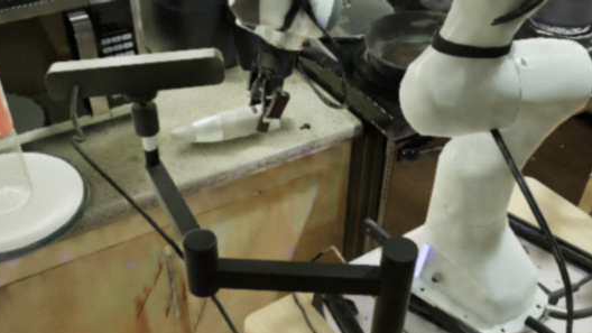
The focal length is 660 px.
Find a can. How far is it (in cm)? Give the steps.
Position in the image: (243, 121)
Opposite edges: (170, 136), (259, 118)
Size in pixels = √((259 - 170)² + (136 - 118)²) = 91 px
Physical size ≈ 17.2 cm
Depth = focal length × physical size / size in pixels = 660 × 17.2 / 91 = 124.7 cm
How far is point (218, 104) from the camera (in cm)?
137.8
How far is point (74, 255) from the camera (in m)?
1.183
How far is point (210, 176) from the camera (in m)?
1.204
